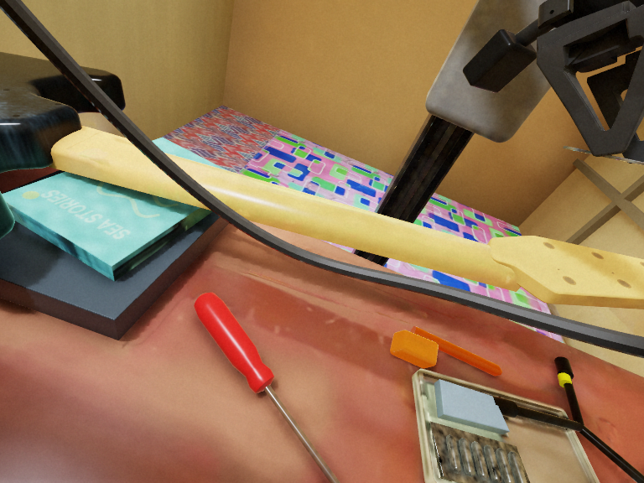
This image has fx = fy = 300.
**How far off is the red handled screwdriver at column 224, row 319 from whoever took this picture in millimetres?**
241 millimeters

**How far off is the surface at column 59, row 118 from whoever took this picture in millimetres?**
249 millimeters

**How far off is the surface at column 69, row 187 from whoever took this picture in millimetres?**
252 millimeters

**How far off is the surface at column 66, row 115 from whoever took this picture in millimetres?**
254 millimeters

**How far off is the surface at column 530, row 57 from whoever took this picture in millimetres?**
271 millimeters

